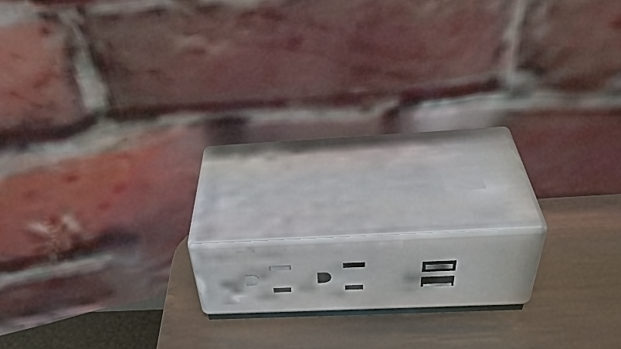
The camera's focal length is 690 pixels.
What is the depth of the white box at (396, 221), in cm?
27.0
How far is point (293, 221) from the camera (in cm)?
27.9
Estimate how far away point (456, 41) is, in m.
0.295
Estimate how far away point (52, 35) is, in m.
0.291
